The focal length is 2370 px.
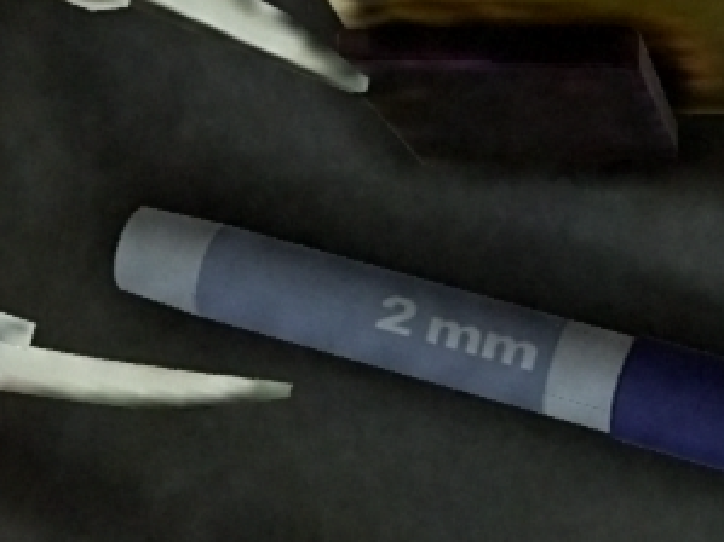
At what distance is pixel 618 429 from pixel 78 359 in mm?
93

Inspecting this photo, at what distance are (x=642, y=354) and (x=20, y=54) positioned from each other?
12.4 centimetres

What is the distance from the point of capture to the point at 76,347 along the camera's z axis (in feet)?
1.39

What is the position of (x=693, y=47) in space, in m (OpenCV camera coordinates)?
(0.053, -0.036, 0.375)

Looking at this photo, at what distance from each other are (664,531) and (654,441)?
17 millimetres

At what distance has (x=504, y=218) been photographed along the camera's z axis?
0.41m

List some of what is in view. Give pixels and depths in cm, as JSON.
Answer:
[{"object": "blue marker pen", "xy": [265, 289], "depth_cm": 40.2}]

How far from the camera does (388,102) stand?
38.7 centimetres

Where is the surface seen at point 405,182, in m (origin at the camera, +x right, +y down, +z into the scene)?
(0.008, -0.016, 0.416)

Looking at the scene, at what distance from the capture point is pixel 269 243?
40.7cm

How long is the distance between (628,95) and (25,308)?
11.9 cm

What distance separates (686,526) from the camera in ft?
1.29

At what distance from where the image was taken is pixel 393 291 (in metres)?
0.40

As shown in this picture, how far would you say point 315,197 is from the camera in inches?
16.54

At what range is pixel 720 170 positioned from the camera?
397mm
